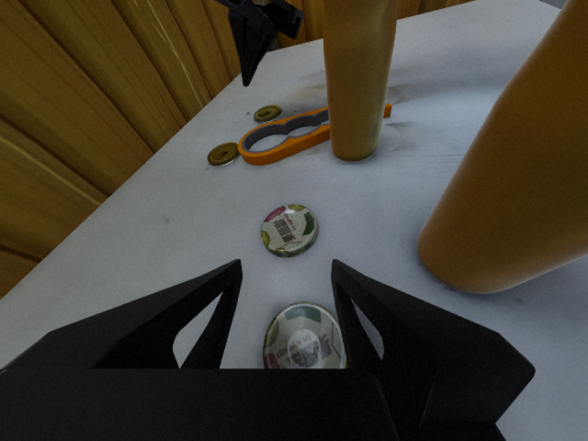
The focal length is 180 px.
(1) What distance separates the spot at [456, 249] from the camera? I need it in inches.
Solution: Approx. 3.9 inches.
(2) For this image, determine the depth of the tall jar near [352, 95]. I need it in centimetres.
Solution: Approx. 16.3 centimetres.
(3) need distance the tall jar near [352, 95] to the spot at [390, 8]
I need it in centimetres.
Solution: Approx. 5.2 centimetres.
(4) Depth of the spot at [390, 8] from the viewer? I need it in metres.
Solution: Approx. 0.127 metres.
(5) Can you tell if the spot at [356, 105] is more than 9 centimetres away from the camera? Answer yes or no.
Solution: Yes.
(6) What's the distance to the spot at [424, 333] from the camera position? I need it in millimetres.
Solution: Approx. 40 millimetres.
